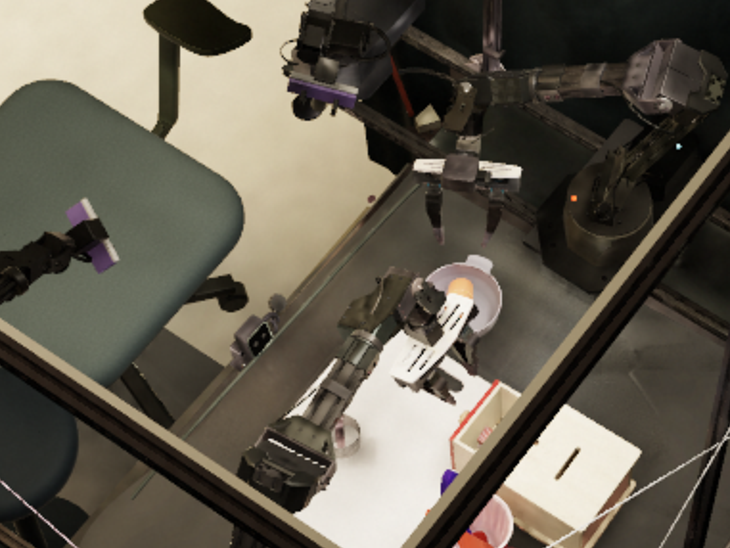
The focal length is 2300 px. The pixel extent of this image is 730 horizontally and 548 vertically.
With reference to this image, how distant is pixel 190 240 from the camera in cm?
385.1

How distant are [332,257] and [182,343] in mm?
866

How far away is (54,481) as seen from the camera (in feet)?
11.817

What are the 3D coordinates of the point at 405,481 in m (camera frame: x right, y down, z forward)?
(0.057, 0.293, 3.242)

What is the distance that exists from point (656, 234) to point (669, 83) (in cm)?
109.7

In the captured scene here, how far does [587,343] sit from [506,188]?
4.416 ft

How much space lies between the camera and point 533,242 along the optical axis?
11.202 ft

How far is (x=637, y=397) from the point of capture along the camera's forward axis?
3301 millimetres

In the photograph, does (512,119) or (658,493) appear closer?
(658,493)

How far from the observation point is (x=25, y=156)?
3949 millimetres

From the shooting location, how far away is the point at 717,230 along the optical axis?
3.439 meters

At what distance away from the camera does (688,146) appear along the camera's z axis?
3.431 m

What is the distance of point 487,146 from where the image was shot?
3.530 metres

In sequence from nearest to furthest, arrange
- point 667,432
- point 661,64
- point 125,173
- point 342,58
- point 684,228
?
1. point 684,228
2. point 661,64
3. point 667,432
4. point 342,58
5. point 125,173

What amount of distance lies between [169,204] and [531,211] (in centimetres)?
72.6

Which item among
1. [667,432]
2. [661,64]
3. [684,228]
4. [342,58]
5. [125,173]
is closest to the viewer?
[684,228]

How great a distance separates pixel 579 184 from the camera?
3371 millimetres

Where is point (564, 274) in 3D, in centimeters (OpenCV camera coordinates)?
(29.3, 0.1, 337.9)

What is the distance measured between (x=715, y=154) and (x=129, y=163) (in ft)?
6.772

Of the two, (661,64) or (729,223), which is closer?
(661,64)

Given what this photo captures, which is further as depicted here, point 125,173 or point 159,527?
point 125,173

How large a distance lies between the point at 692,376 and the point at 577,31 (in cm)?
52.9

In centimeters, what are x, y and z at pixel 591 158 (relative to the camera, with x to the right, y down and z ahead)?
(34.5, -17.7, 351.3)
